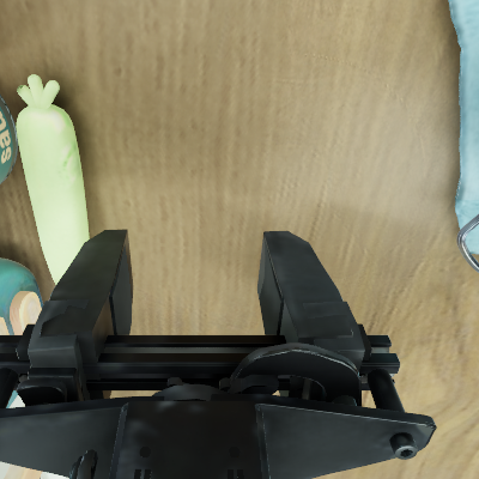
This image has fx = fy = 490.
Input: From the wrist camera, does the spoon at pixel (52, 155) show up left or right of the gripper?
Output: Left.
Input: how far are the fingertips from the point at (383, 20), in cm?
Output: 9.7 centimeters.
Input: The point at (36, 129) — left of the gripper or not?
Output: Yes.
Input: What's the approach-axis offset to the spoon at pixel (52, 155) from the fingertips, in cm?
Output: 4.0 centimeters.
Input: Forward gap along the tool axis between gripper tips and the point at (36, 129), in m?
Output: 0.041 meters.
